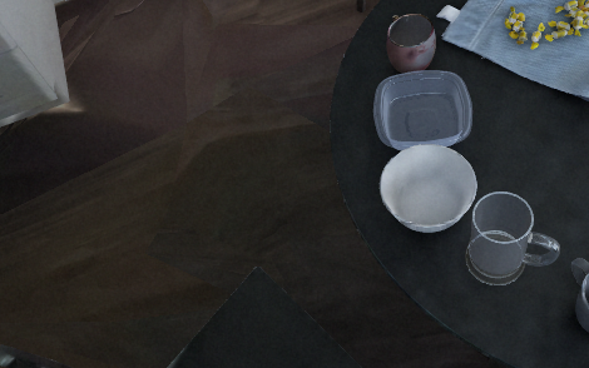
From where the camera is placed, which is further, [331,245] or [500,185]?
[331,245]

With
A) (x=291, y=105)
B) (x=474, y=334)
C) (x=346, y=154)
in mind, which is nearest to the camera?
(x=474, y=334)

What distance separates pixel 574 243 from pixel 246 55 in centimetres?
157.2

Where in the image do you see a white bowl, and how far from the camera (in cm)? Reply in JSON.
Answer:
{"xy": [426, 172], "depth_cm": 125.5}

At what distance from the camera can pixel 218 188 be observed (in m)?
2.225

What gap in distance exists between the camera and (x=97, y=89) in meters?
2.533

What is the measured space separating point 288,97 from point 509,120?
115.6 cm

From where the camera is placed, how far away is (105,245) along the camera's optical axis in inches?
86.28

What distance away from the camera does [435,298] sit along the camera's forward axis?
1157 millimetres

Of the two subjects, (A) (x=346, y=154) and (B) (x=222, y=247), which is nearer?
(A) (x=346, y=154)

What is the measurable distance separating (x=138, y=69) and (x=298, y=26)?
615 millimetres

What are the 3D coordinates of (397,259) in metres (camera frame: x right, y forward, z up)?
(0.177, 1.201, -0.130)

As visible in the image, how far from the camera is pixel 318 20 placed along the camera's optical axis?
2509mm

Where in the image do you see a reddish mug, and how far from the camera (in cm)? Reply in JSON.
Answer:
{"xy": [416, 31], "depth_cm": 138.2}

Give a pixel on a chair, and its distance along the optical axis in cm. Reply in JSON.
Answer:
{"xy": [297, 362], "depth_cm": 147.1}

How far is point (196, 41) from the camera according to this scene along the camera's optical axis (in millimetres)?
2565

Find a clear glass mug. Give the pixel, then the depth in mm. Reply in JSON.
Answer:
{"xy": [498, 255], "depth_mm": 1062}

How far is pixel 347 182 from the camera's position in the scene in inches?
50.84

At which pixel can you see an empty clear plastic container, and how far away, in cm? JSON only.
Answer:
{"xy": [426, 94], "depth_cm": 135.4}

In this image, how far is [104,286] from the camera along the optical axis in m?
2.121

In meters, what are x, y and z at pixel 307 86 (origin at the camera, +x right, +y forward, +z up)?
(0.045, 2.367, 0.333)

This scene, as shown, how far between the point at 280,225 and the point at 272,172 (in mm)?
196
